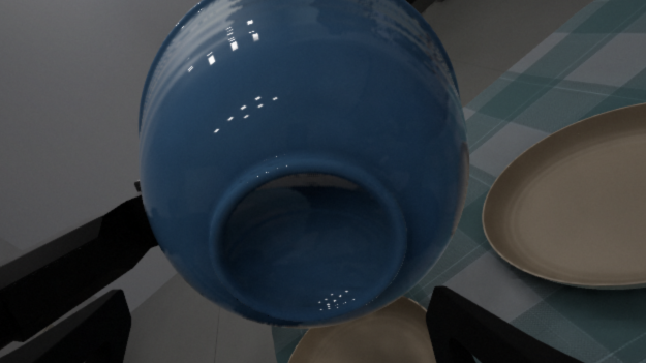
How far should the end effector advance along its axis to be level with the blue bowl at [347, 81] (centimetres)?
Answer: Approx. 3.5 cm.
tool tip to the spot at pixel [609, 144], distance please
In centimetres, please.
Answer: Approx. 42.1 cm.
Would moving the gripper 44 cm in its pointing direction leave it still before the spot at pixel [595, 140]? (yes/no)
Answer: No.
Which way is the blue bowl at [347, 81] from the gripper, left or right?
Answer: Right.
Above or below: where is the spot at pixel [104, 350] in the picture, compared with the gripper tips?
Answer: Below.
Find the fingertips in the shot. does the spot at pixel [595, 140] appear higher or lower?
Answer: Higher.
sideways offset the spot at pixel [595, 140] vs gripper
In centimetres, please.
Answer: Right by 32.2 cm.
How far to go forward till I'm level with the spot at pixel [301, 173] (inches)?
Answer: Approx. 0.8 in.
